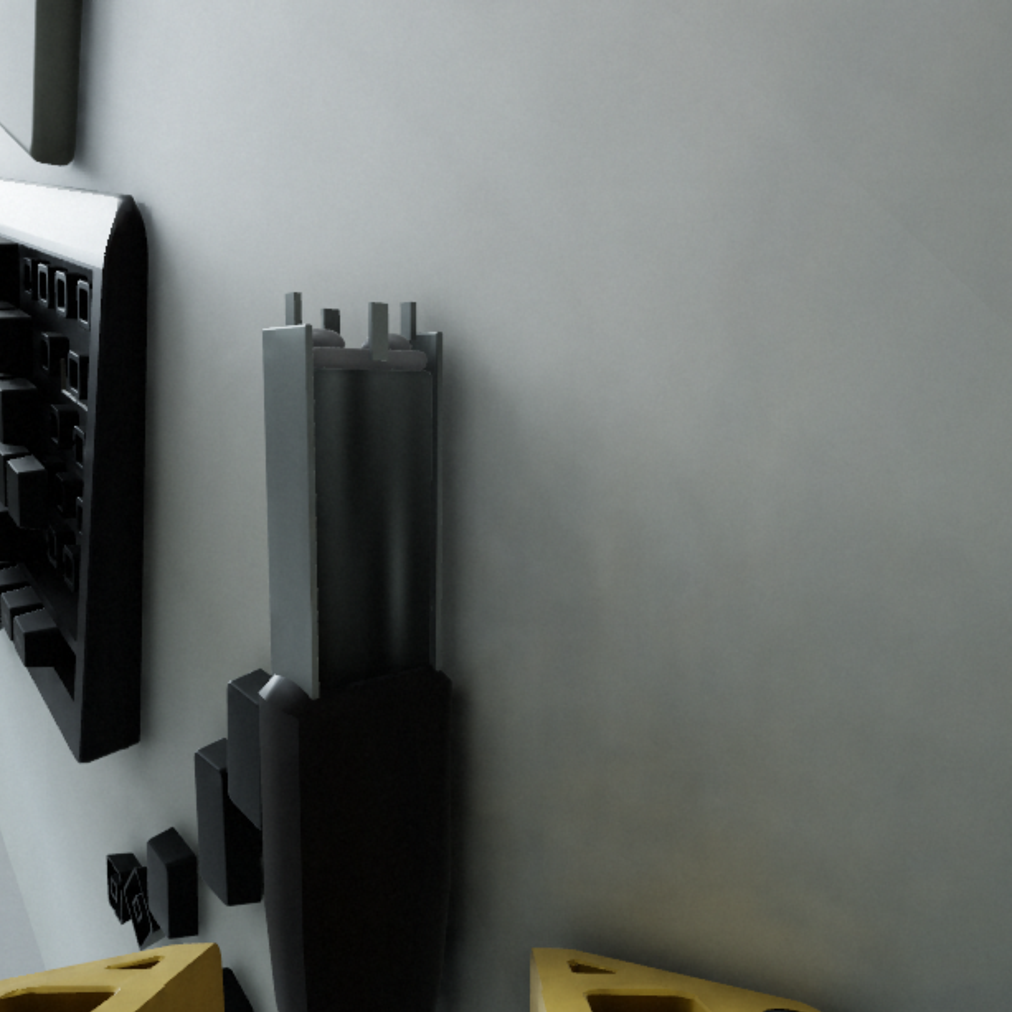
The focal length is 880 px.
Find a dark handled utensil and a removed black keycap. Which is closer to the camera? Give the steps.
Dark handled utensil: pixel (383, 791), depth ≈ 11.5 cm
Removed black keycap: pixel (169, 874), depth ≈ 21.3 cm
Comparison: 11.5 < 21.3
Answer: dark handled utensil
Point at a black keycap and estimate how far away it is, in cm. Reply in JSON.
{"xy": [20, 471], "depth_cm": 24.1}
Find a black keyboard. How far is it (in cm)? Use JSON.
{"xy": [9, 264], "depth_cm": 26.6}
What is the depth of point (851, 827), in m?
0.078
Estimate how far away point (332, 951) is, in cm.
11.4
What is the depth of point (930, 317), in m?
0.069
